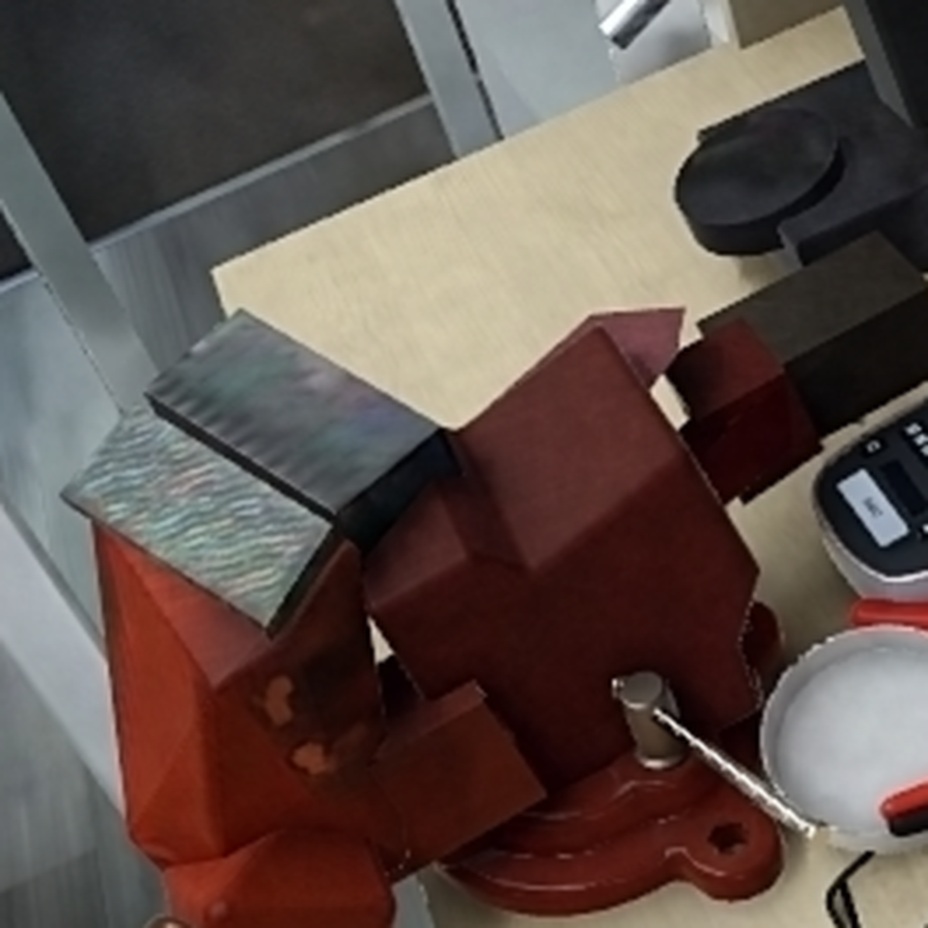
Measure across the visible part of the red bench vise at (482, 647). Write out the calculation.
Physical size ≈ 26.5 cm
Endpoints: (196, 343), (719, 899)
Size in the image = √((719 - 196)² + (899 - 343)²) = 763 px
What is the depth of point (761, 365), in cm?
65.8
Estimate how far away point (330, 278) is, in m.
0.961
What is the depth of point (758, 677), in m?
0.665
